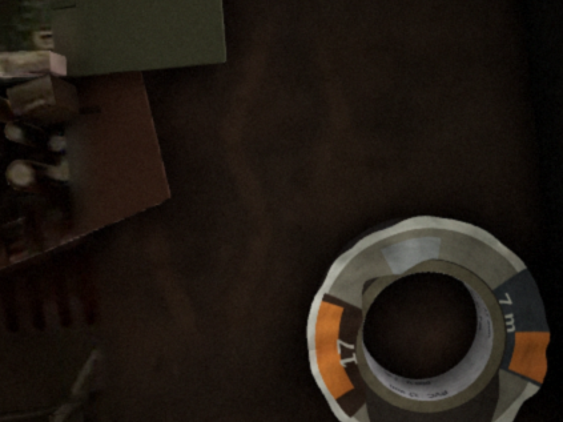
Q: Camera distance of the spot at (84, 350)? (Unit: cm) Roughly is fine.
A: 18
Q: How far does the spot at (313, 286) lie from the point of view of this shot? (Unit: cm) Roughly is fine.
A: 17
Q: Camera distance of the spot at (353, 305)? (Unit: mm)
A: 155
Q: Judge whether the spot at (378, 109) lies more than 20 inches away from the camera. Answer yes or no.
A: No
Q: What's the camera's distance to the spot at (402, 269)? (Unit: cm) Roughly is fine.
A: 15
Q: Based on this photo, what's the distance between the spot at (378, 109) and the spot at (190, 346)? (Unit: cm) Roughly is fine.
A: 9
